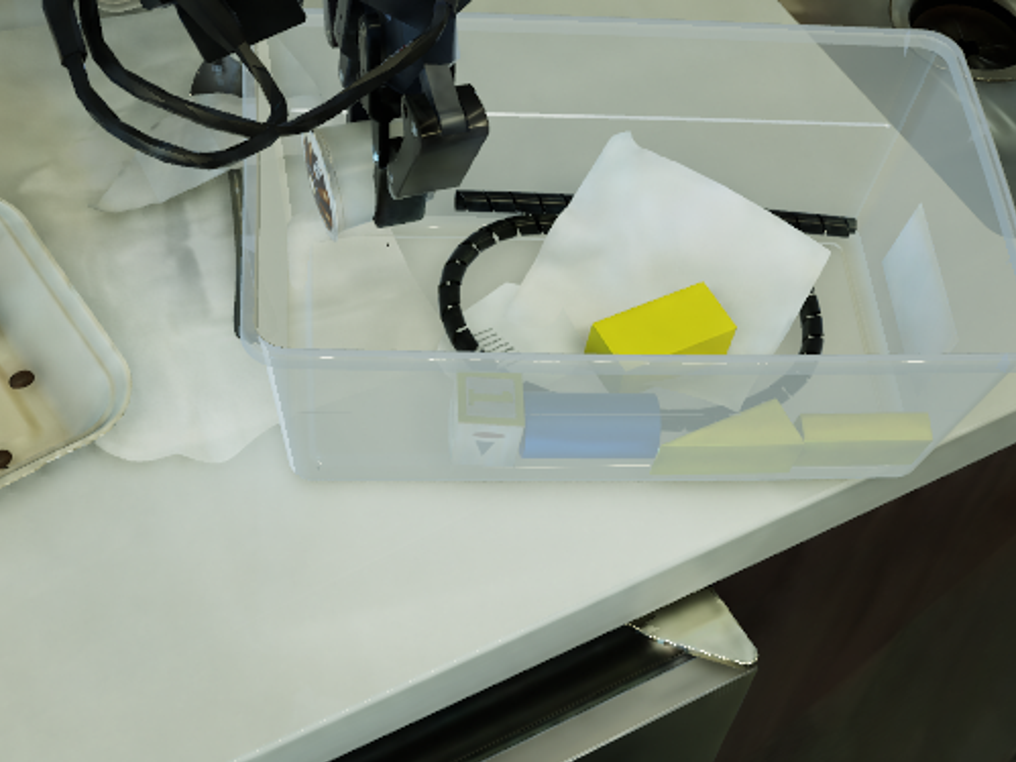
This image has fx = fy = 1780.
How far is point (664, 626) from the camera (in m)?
0.81
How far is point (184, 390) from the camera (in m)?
0.80
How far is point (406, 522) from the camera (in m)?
0.77
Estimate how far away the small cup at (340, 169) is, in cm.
71.9
